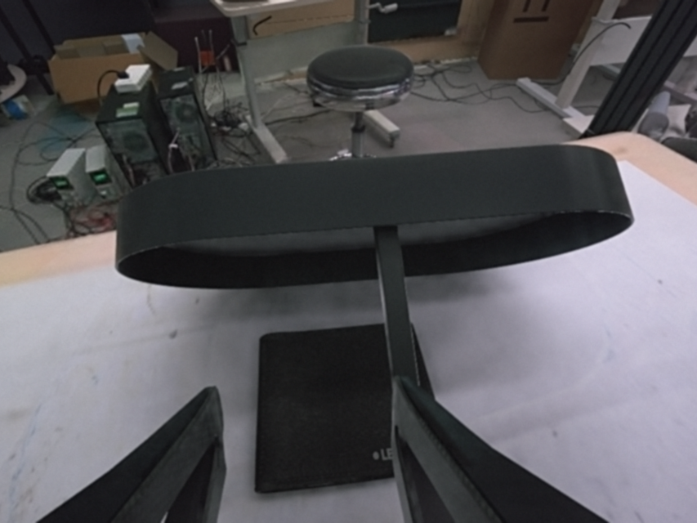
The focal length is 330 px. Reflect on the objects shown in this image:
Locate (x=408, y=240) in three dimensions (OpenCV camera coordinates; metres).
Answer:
(0.049, -0.018, 0.283)

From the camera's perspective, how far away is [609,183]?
16.1cm

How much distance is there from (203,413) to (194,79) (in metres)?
1.611

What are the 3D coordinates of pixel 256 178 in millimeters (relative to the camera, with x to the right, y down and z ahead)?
(-40, -36, 142)

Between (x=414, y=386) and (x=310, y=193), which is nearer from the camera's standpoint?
(x=414, y=386)

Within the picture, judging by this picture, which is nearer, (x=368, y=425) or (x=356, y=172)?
(x=356, y=172)

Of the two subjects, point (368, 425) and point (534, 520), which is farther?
point (368, 425)

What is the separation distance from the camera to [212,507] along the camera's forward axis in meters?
0.075

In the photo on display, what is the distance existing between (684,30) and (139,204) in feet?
4.230

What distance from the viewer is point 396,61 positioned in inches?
38.19

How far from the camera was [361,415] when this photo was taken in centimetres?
20.7

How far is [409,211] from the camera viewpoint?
14.4cm

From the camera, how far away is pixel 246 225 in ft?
0.451

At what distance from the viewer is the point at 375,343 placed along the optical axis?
237mm

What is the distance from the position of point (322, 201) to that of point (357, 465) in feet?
0.491

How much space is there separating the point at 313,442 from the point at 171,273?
0.153 metres

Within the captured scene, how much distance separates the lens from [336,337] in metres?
0.239
